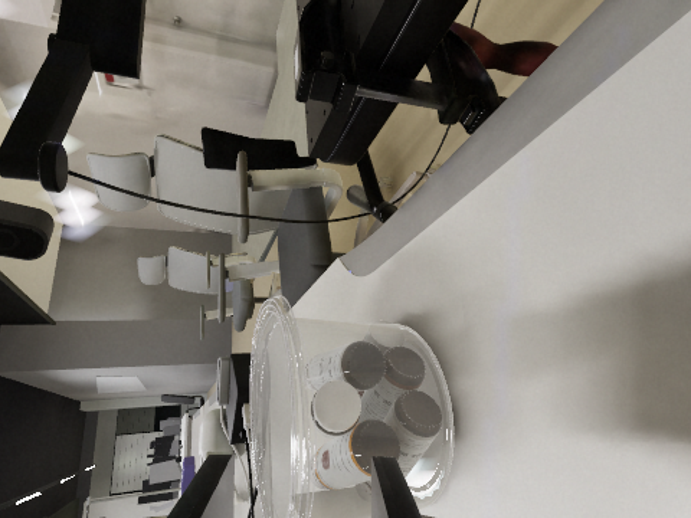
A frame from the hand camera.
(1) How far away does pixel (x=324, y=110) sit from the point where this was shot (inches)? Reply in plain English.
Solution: Pixel (x=324, y=110) sits 11.0 inches from the camera.
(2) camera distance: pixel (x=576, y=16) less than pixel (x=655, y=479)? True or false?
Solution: false
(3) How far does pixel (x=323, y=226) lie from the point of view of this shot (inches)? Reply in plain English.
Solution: Seen from the camera, pixel (x=323, y=226) lies at a depth of 54.0 inches.
